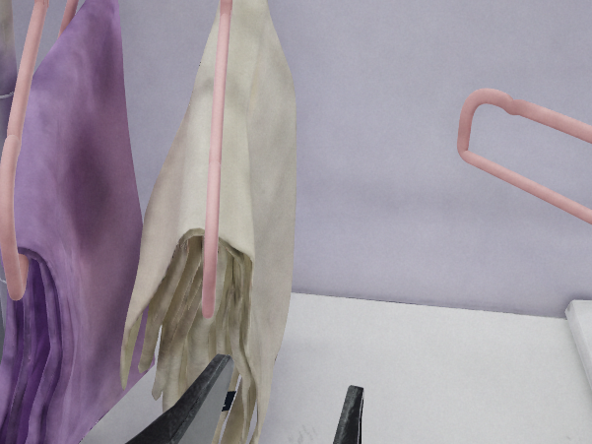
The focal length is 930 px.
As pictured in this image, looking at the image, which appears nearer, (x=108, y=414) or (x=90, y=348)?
(x=90, y=348)

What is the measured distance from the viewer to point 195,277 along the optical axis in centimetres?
52.6

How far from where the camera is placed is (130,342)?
0.60 metres

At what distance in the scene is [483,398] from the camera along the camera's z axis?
2.907 ft

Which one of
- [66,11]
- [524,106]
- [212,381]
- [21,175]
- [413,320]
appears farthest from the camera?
[413,320]

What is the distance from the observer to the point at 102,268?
2.003ft

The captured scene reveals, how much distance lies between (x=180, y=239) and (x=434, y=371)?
471 mm

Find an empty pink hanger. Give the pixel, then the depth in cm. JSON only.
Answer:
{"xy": [559, 119], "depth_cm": 66.1}

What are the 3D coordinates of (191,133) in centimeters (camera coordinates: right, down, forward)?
(-6.0, -5.1, 54.1)

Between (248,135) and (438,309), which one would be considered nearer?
(248,135)

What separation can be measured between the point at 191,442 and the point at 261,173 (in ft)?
1.12

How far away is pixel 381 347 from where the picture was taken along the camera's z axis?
921 millimetres

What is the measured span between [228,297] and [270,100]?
0.19 m

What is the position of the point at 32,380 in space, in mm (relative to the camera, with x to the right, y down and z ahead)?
(-154, 93, 549)

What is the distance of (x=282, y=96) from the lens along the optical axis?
2.262ft

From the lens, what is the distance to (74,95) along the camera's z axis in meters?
0.58

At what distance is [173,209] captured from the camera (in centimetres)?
53.2

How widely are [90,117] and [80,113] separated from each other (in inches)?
0.59
